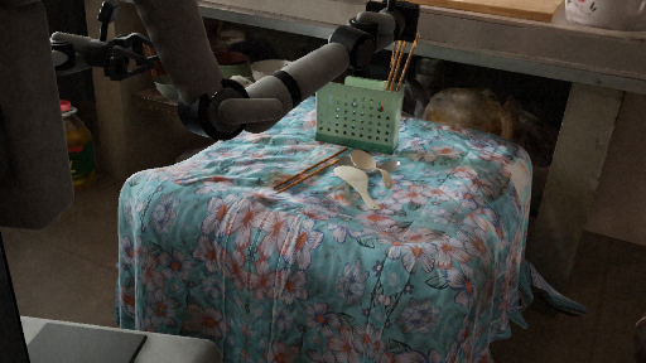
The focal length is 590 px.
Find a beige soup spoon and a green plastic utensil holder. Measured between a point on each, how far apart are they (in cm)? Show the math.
Beige soup spoon: at (361, 161), depth: about 124.2 cm
Green plastic utensil holder: at (369, 116), depth: about 128.0 cm
Offset in the image plane: about 10.2 cm
Depth offset = 128.0 - 124.2 = 3.8 cm
Distance = sqrt(offset in the image plane^2 + depth offset^2) = sqrt(10.2^2 + 3.8^2) = 10.9 cm
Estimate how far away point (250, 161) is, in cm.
123.0
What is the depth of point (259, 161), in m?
1.236
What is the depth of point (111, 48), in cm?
118.4
